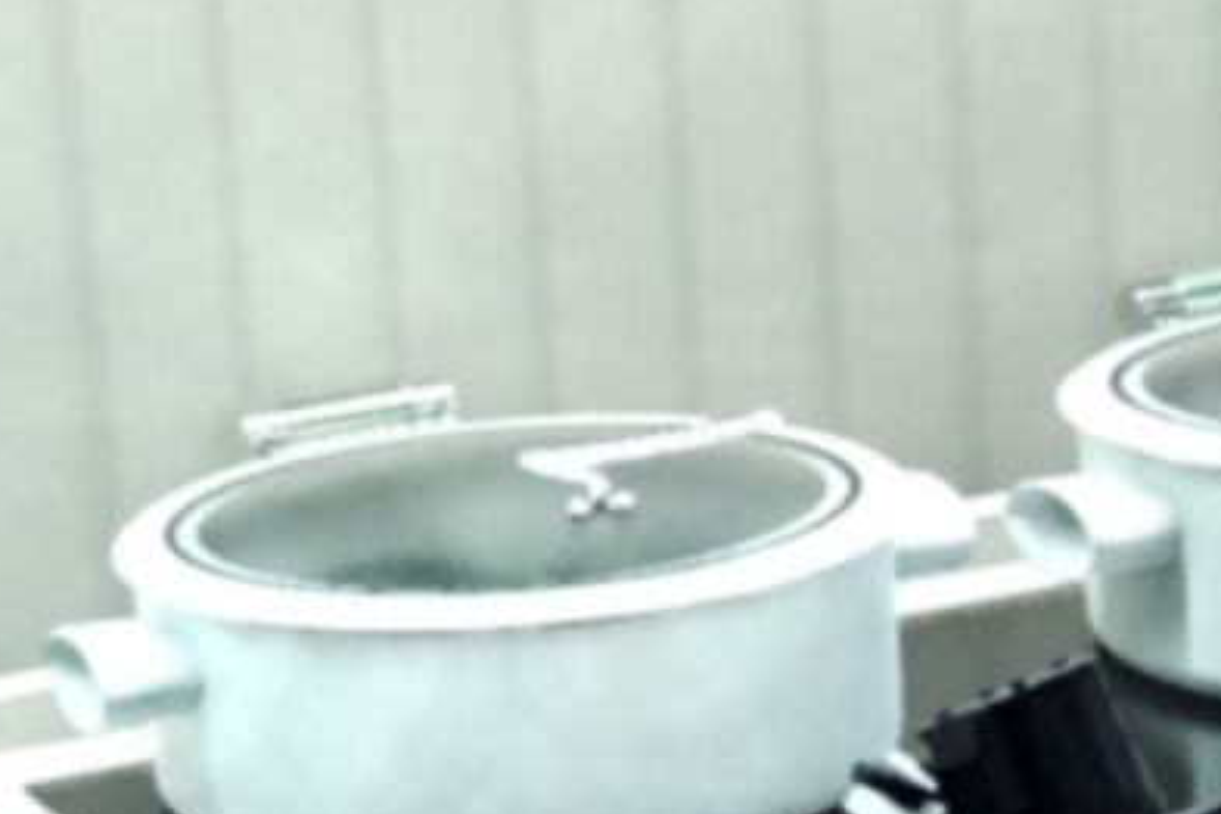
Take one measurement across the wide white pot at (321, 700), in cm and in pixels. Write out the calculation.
Actual size ≈ 31.7 cm
Edges: (136, 597), (900, 676)
Size in pixels = √((900 − 136)² + (676 − 597)²) = 768 px
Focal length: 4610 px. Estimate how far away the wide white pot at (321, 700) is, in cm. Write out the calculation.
Distance = focal length × actual size / size in pixels = 4610 × 31.7 / 768 = 190.3 cm
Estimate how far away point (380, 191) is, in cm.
215.3
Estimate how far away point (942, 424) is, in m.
2.274
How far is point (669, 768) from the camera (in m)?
1.832
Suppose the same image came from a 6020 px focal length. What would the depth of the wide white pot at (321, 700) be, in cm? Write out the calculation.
Distance = focal length × actual size / size in pixels = 6020 × 31.7 / 768 = 248.5 cm
